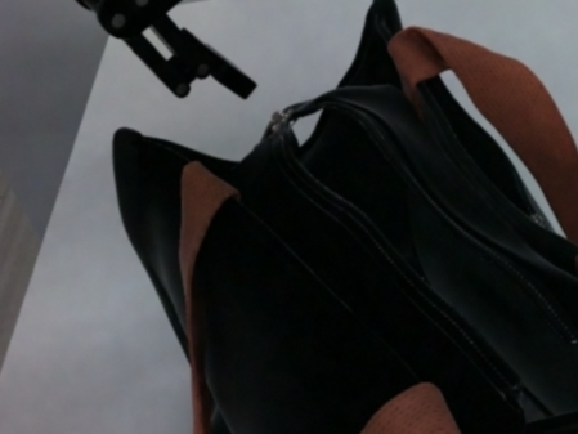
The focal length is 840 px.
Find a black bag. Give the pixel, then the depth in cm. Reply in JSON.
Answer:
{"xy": [407, 397], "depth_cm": 21.6}

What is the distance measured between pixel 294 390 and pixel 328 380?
0.018m

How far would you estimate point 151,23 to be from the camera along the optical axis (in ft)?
0.886

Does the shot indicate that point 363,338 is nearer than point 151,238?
Yes

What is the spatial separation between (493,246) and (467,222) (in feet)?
0.051

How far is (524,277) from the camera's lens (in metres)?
0.227

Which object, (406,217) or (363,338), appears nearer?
(363,338)

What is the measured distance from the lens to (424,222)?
0.404 meters

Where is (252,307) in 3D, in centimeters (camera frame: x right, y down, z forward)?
(-1.2, 3.0, 27.8)

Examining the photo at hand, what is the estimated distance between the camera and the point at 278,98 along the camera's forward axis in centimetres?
62.4

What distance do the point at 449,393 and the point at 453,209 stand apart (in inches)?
2.46

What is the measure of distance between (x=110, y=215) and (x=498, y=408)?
39.6cm

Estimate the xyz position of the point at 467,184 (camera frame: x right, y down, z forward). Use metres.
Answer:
(0.060, -0.011, 0.284)

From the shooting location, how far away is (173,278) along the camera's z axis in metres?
0.333

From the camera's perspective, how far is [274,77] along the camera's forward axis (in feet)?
2.117

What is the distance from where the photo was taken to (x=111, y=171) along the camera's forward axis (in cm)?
59.9

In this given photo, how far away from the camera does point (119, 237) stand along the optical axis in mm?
547

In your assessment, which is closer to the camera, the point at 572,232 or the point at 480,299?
the point at 572,232
